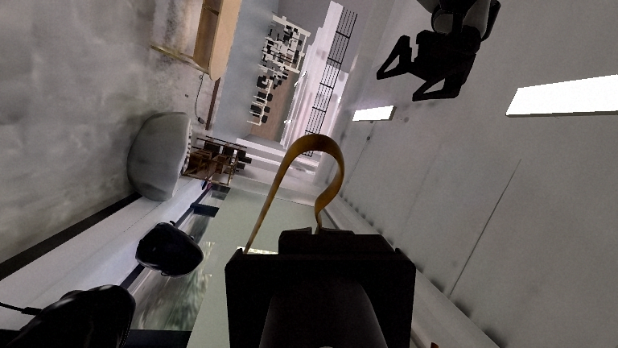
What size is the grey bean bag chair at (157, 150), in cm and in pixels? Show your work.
True size: about 81.5 cm
Opposite edges: (146, 198), (167, 112)
Size in pixels = sqrt((167 - 146)^2 + (198 - 112)^2) = 89 px
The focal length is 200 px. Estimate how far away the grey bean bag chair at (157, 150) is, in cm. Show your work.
Distance from the camera = focal length * true size / size in pixels = 200 * 81.5 / 89 = 183.1 cm
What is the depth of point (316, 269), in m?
0.102
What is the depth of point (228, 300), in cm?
10.7
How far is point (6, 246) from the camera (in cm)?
93.7
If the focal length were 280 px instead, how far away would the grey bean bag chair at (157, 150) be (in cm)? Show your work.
Distance from the camera = focal length * true size / size in pixels = 280 * 81.5 / 89 = 256.4 cm
